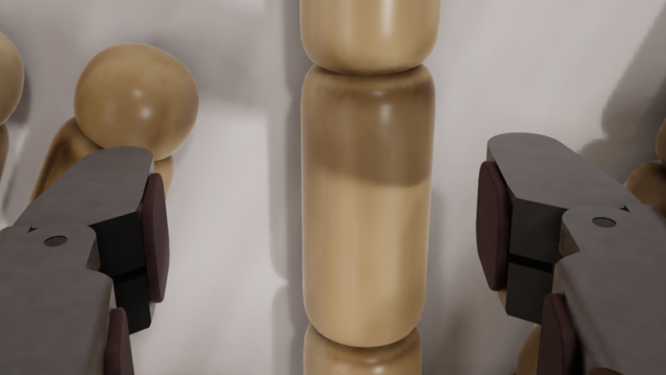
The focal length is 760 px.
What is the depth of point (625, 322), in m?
0.13
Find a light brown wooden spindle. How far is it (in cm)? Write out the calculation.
Position in the image: (348, 193)
Edge pixels: (300, 137), (434, 137)
Apparent size = 434 - 300 = 134 px
True size ≈ 4.6 cm
Distance from the camera = focal length × true size / apparent size = 760 × 4.6 / 134 = 26.1 cm
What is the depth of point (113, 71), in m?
0.26
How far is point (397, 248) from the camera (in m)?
0.27
